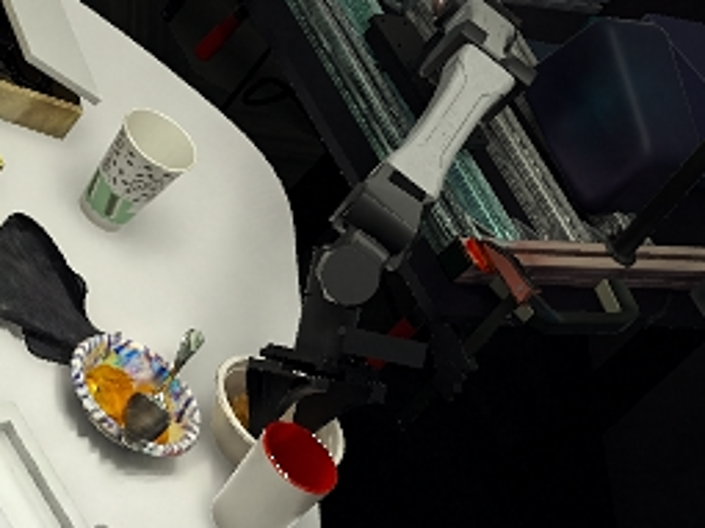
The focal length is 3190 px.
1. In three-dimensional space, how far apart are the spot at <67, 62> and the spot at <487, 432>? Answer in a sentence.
The vector from the spot at <67, 62> to the spot at <487, 432> has a length of 1.61 metres.
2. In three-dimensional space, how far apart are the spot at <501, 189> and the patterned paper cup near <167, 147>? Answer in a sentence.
The vector from the spot at <501, 189> to the patterned paper cup near <167, 147> has a length of 0.52 metres.
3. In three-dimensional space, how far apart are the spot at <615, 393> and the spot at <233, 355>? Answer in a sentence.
The vector from the spot at <615, 393> to the spot at <233, 355> has a length of 1.41 metres.
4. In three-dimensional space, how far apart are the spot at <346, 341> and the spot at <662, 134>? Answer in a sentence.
The vector from the spot at <346, 341> to the spot at <662, 134> has a length of 0.77 metres.
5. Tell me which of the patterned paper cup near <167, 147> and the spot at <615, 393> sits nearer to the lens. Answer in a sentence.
Looking at the patterned paper cup near <167, 147> and the spot at <615, 393>, what sits nearer the lens is the patterned paper cup near <167, 147>.
